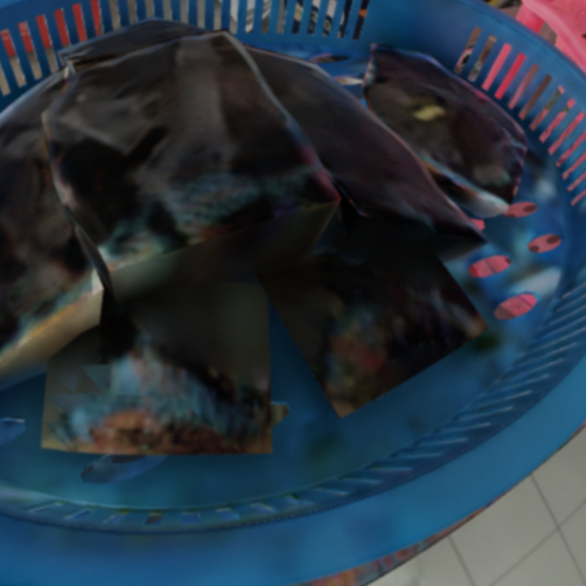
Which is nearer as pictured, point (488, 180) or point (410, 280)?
point (410, 280)

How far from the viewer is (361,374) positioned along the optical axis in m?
0.117

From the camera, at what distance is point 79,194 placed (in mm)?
104

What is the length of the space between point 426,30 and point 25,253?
0.191 m

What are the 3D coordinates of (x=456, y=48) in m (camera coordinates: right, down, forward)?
(0.077, -0.107, 0.205)

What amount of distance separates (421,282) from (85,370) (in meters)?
0.086

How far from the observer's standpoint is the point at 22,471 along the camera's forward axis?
4.02 inches

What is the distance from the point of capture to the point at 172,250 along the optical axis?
99mm

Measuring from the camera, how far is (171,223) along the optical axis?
10.2 cm

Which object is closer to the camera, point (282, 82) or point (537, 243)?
point (282, 82)

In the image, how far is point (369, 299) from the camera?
0.123m

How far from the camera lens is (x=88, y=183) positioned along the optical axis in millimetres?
105

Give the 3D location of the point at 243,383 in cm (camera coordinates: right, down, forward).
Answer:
(-1.1, 2.1, 11.7)

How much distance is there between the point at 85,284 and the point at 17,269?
1.9cm

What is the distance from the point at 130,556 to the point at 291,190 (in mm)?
81

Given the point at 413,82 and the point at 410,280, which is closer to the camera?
the point at 410,280

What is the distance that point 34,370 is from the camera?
0.353 feet
